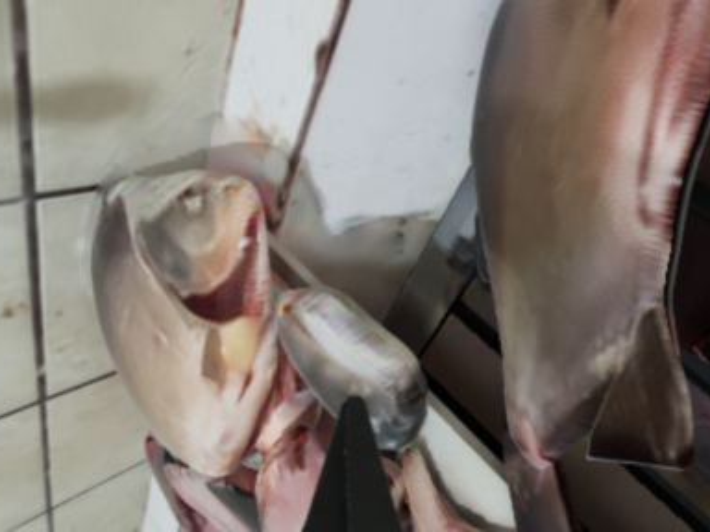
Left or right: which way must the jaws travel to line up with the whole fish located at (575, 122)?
Right.
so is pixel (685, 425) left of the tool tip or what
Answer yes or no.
No.
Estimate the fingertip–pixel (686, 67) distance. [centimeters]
Around 20.6 centimeters.
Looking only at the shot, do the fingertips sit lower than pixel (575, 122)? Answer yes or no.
Yes.
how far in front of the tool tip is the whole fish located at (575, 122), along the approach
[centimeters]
Around 17.3 centimeters.
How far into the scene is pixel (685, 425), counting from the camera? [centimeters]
Around 20.1 centimeters.
